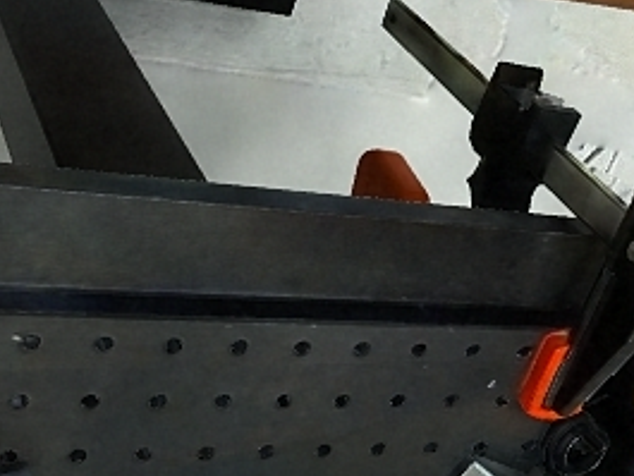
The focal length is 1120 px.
Along the camera's viewing axis, point (319, 273) is 41.2 cm out.
Point (328, 431) and point (460, 135) differ in depth, and the closer of them is point (328, 431).
Measured from the camera, point (5, 127) is 65.8 cm away.
Point (395, 204) sits 42.3 cm from the camera.
